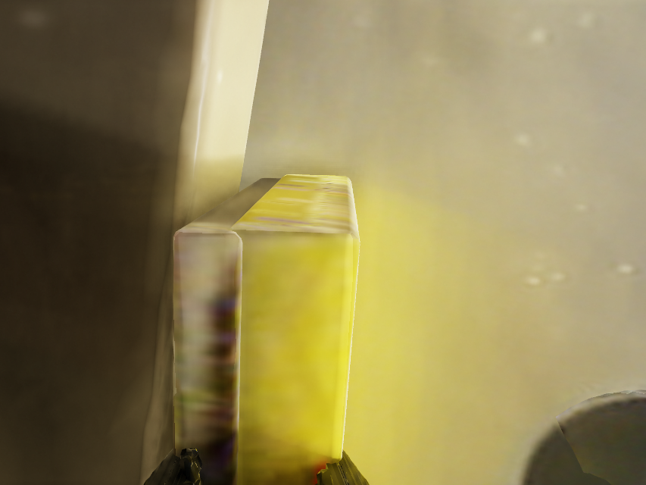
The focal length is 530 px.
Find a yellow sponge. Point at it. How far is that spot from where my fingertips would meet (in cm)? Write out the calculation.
Where the fingertips would meet: pixel (258, 457), depth ≈ 9.6 cm
Yellow sponge: pixel (231, 305), depth ≈ 7.4 cm
Forward = object depth - fingertip depth = 7.4 - 9.6 = -2.2 cm
Right of the fingertips ≈ -0.3 cm
Down from the fingertips ≈ -3.0 cm
Distance = √(forward² + right² + down²) = √((-2.2)² + (-0.3)² + (-3.0)²) = 3.7 cm
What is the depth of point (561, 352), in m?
0.144
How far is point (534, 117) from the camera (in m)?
0.138
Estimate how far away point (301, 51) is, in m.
0.147
